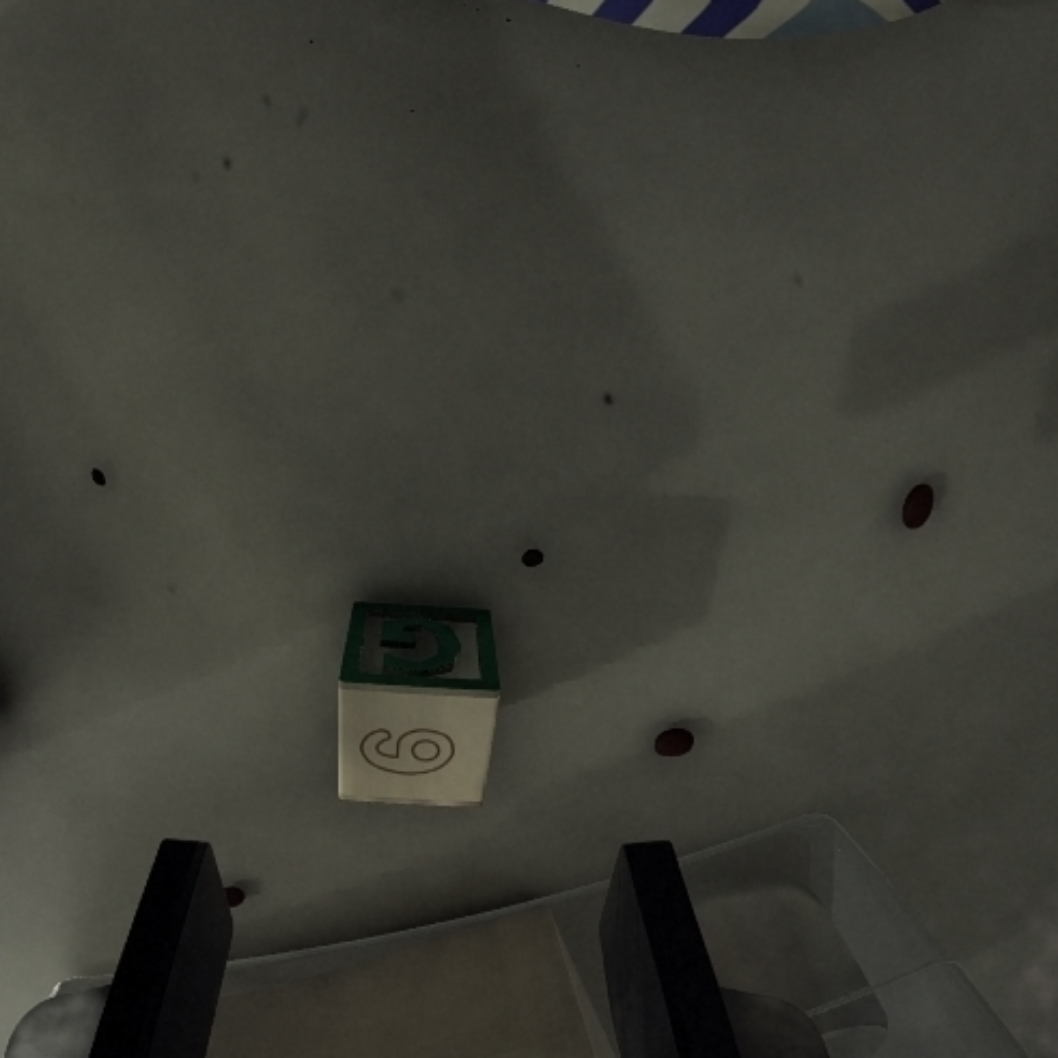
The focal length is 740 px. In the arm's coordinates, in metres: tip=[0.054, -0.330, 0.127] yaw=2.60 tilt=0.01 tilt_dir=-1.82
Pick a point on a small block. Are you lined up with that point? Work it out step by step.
Small block: pixel (404, 692)
Where the gripper would land: (419, 717)
Error right in the picture ≈ -0.003 m
Error up in the picture ≈ 0.005 m
Picture right, in the arm's axes = (cos(yaw), sin(yaw)) = (cos(2.60), sin(2.60)) = (-0.857, 0.516)
Picture up, in the arm's axes = (-sin(yaw), cos(yaw)) = (-0.516, -0.857)
Move = error right · picture right + error up · picture up = -0.003 · (-0.857, 0.516) + 0.005 · (-0.516, -0.857) = (0.000, -0.006) m
Goal = tip + move = (0.054, -0.330) + (0.000, -0.006) = (0.054, -0.336) m
Distance to move = √(0.000² + (-0.006)²) = 0.006 m
Lined up (within 0.02 m)? 0.006 < 0.02, so yes
